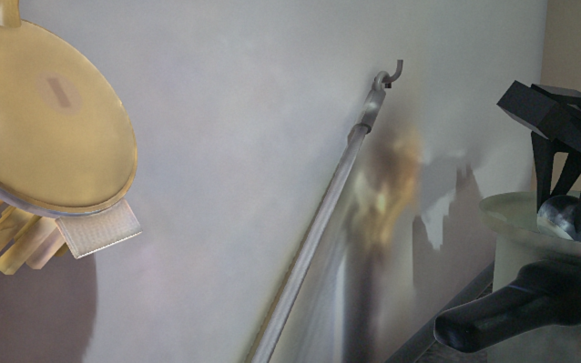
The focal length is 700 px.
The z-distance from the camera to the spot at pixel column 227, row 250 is 38 cm.
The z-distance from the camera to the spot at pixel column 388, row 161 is 58 cm.
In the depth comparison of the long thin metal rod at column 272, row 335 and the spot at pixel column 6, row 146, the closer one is the spot at pixel column 6, row 146.
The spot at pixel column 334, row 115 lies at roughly 48 cm from the camera.
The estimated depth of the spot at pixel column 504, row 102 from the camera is 51 cm.
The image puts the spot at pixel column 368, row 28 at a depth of 51 cm.
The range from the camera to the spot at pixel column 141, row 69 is 30 cm.
